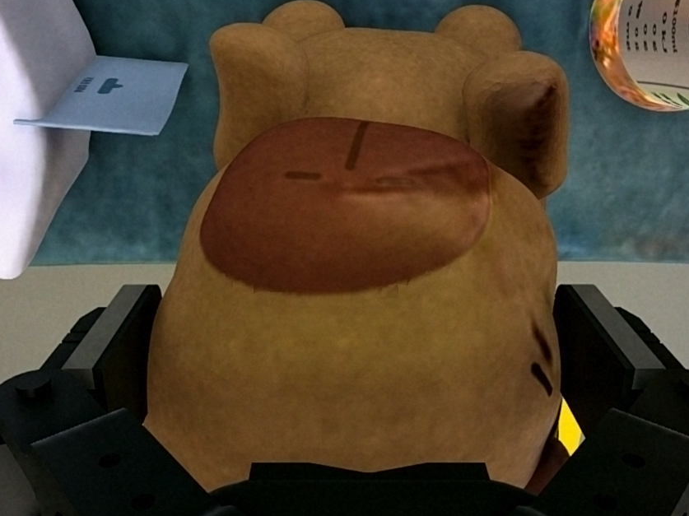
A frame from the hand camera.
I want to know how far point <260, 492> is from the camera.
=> 8.3cm
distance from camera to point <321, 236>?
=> 11.9cm
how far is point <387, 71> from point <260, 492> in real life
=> 12.8cm
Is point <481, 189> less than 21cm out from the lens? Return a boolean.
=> true
